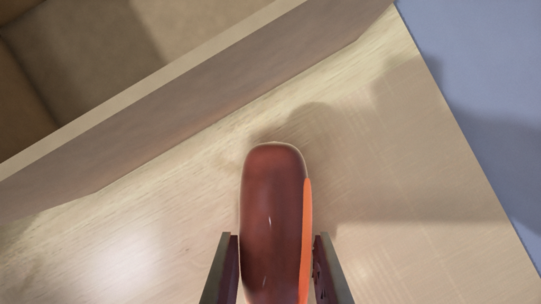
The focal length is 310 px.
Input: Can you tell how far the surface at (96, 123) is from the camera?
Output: approx. 6.1 cm
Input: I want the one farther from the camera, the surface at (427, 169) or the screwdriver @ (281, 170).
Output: the surface at (427, 169)
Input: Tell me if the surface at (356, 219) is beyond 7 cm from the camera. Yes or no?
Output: yes
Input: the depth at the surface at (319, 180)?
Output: approx. 16.5 cm
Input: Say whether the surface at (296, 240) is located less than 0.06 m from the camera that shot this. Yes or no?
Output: no
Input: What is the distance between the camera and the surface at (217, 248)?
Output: approx. 11.9 cm
